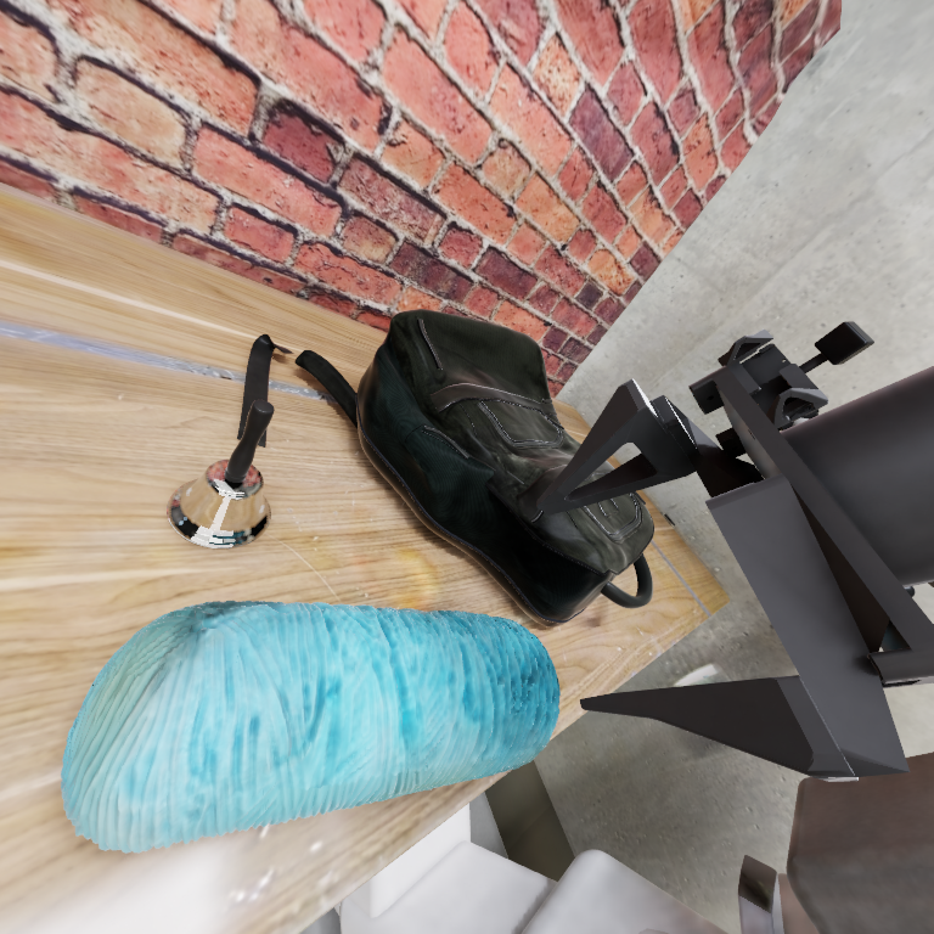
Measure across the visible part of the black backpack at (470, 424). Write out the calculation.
True size ≈ 40.4 cm
Endpoints: (391, 320), (599, 594)
Size in the image = √((599 − 391)² + (594 − 320)²) = 344 px
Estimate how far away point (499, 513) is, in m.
0.399
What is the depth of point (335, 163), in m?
0.520
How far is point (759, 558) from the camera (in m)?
0.105
